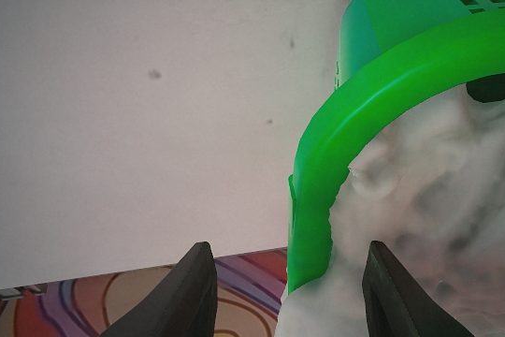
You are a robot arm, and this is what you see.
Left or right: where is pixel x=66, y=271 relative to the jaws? Left
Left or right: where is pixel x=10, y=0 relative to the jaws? Left
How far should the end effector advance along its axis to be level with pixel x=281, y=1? About 11.1cm
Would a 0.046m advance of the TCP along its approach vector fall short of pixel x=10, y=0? Yes
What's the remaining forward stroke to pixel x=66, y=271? About 14.9cm
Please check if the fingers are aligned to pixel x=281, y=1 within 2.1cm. No
